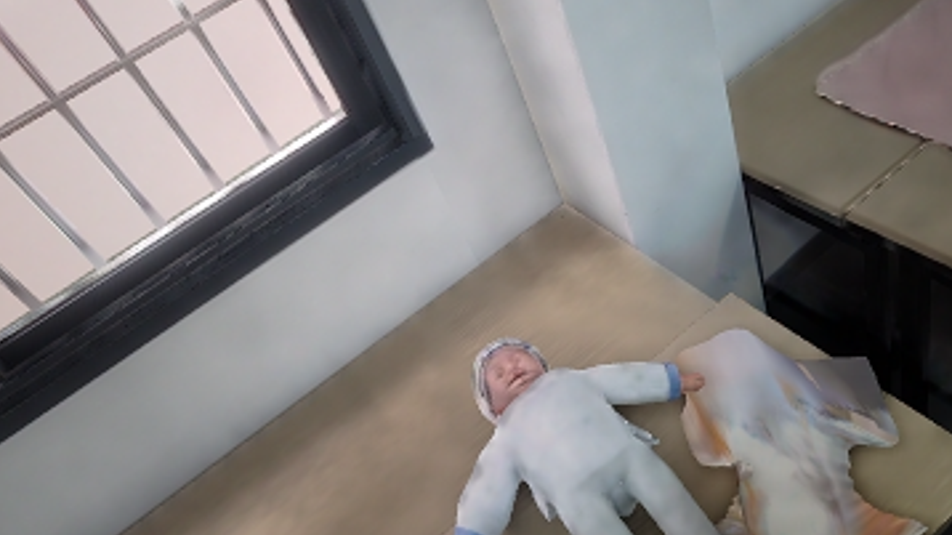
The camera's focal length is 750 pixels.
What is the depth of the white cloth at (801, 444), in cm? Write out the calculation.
Real size ≈ 20.9 cm
Edge pixels: (733, 465), (890, 417)
Size in the image = √((890 − 733)² + (465 − 417)²) = 164 px
Distance from the camera = focal length × real size / size in the image = 750 × 20.9 / 164 = 95.6 cm
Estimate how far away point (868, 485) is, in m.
0.920
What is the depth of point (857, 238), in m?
1.451
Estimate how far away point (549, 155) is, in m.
1.404
